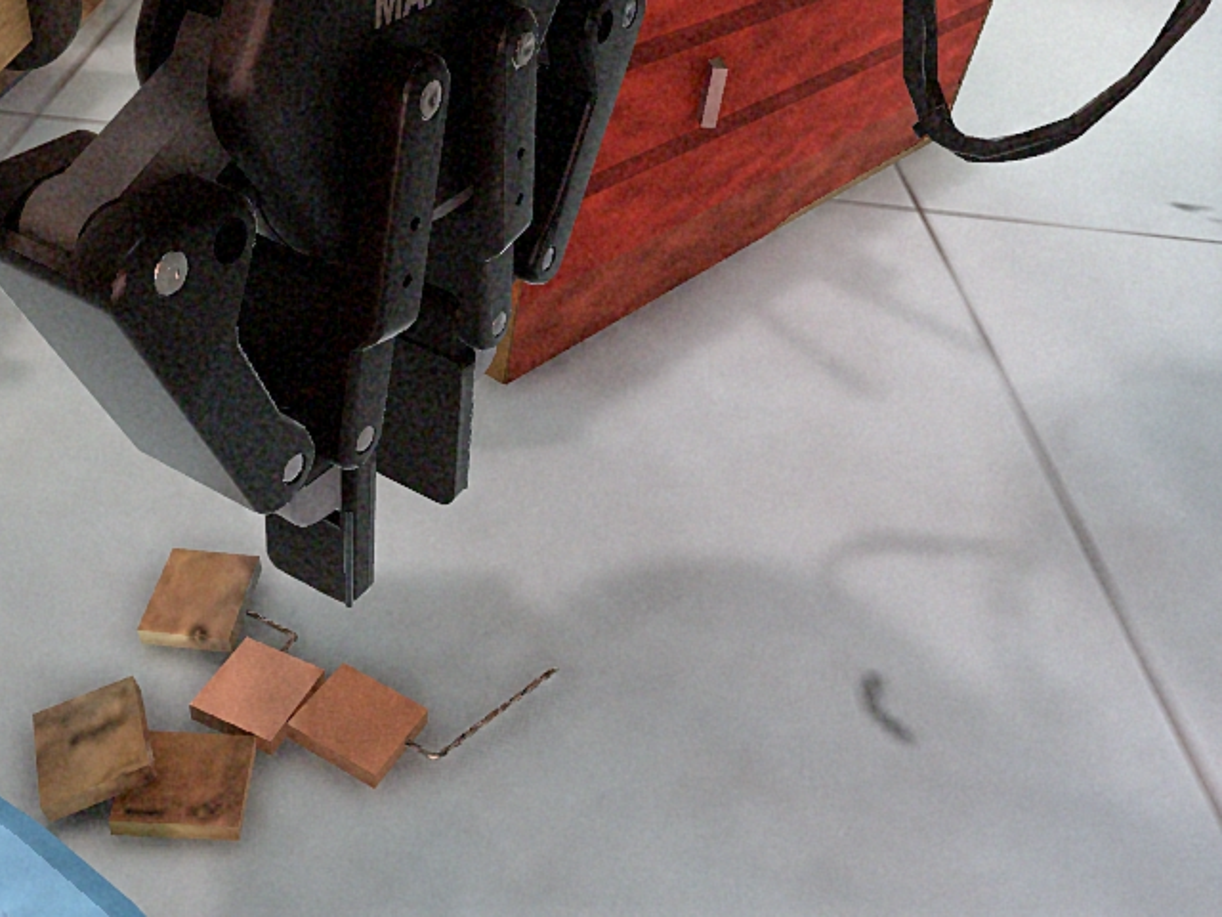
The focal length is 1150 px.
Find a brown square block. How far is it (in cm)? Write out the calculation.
Location: (214, 789)
Edge pixels: (179, 838), (185, 731)
Size in the image = √((185 − 179)² + (838 − 731)²) = 107 px
Real size ≈ 2.5 cm
Depth = focal length × real size / size in the image = 1150 × 2.5 / 107 = 26.9 cm
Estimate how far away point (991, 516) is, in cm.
36.5
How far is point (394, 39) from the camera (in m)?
0.157
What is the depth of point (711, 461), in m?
0.374
